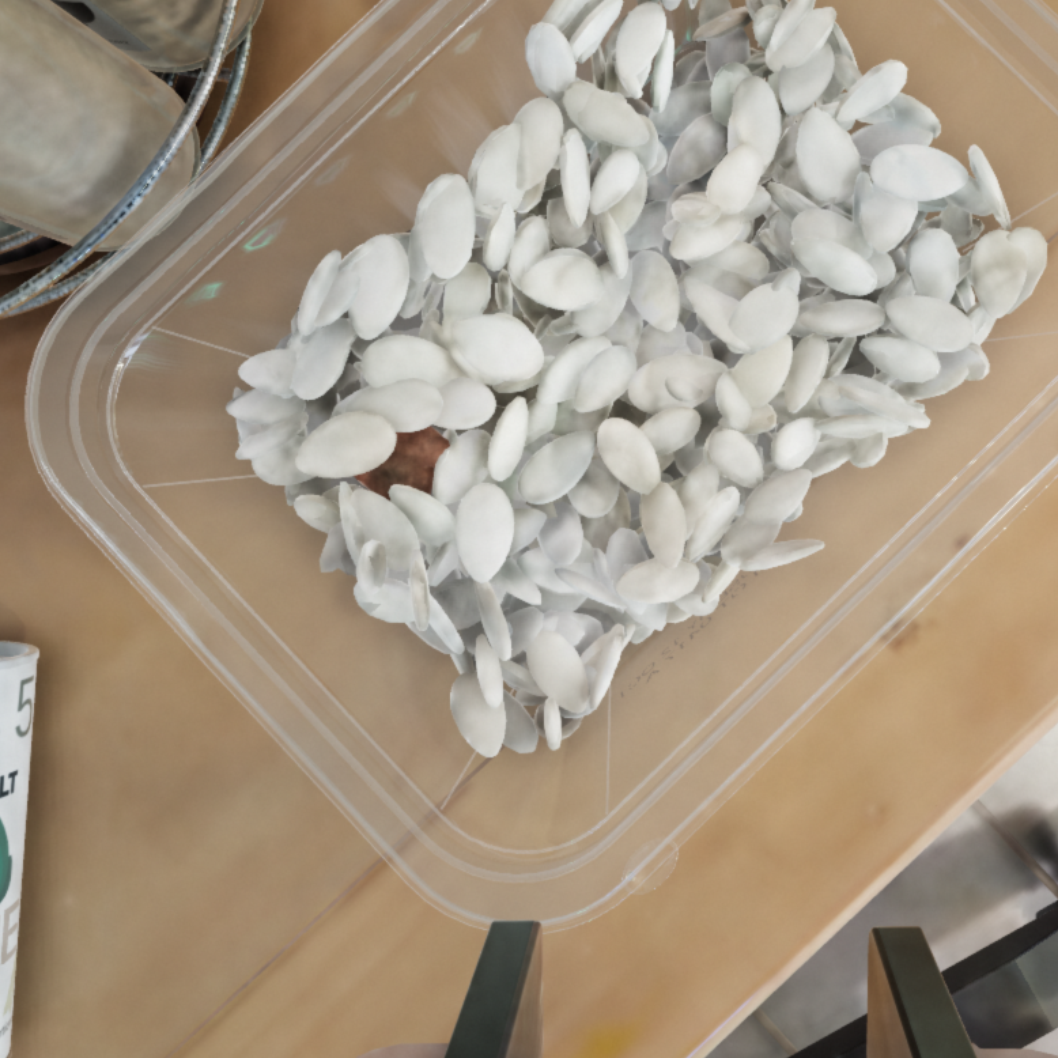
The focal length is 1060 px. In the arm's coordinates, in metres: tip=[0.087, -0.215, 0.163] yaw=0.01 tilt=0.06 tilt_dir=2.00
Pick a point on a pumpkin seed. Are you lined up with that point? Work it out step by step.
Pumpkin seed: at (479, 520)
Where the gripper would land: (707, 788)
Offset right in the image ≈ -0.045 m
Offset up in the image ≈ 0.063 m
Image right, in the arm's axes = (cos(yaw), sin(yaw)) = (cos(0.01), sin(0.01)) = (1.000, 0.010)
Image up, in the arm's axes = (-sin(yaw), cos(yaw)) = (-0.010, 1.000)
Move = offset right · image right + offset up · image up = -0.045 · (1.000, 0.010) + 0.063 · (-0.010, 1.000) = (-0.046, 0.063) m
Target = tip + move = (0.087, -0.215) + (-0.046, 0.063) = (0.041, -0.152) m
Length of the move = √((-0.046)² + 0.063²) = 0.078 m
Lined up (within 0.02 m)? 0.078 ≥ 0.02, so no
